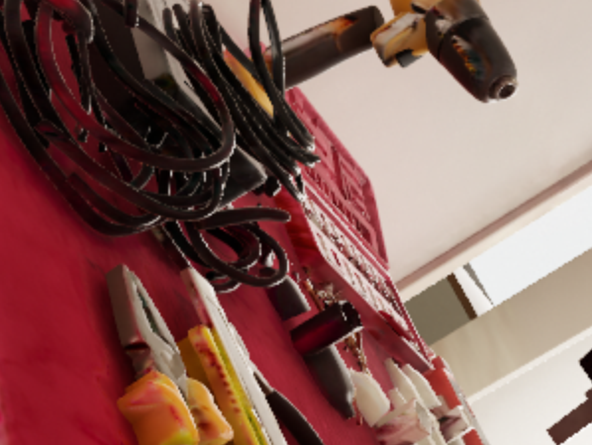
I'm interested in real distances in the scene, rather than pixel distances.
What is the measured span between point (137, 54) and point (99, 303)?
0.167m

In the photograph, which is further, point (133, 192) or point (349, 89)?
point (349, 89)

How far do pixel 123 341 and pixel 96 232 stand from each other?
0.209ft

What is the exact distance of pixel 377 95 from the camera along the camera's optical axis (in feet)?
3.152

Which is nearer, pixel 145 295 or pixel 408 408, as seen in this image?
pixel 145 295

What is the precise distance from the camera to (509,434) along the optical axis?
236.2 cm

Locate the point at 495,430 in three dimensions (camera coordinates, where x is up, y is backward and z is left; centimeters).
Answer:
(-56.0, -227.2, -53.8)

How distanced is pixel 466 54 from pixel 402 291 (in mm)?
770

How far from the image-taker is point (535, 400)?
2.192 metres

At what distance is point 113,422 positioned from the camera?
0.280m

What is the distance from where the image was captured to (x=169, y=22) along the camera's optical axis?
42.8 cm

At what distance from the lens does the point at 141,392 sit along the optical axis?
28.5 centimetres

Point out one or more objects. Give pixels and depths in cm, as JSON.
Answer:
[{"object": "black cable coil", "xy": [179, 123], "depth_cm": 38.5}, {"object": "yellow cordless drill", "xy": [460, 46], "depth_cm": 55.2}, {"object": "white socket housing", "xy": [404, 438], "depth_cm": 54.3}]

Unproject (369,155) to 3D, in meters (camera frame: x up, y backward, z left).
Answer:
(0.080, -1.036, -0.088)

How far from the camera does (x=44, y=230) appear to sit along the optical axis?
0.317 metres

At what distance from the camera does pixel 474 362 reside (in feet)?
6.355

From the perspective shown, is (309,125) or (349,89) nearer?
(309,125)

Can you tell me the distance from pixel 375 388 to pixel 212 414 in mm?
269
